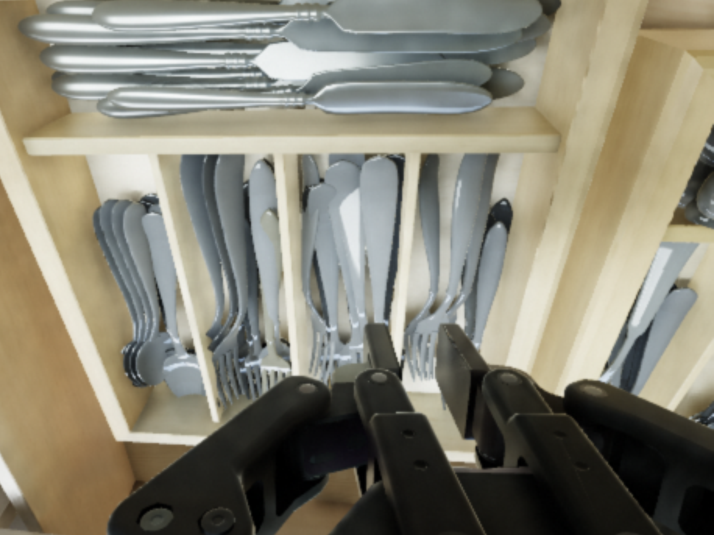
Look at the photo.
- how far up or down should you move the gripper, in its own frame, to line up on the cutlery at <318, 53> (centimeters)? No need to be exact. Just the number. Count up as positive.
= 11
- how far up or down should you move the gripper, in its own frame, to line up on pixel <356, 354> (centimeters)? No need to be exact. Just the number. Count up as positive.
= -8
- Relative to my fingertips, how far to the side is the cutlery at <318, 53> (centimeters)? No need to be exact. Just the number. Use signs: + is right.
= -3
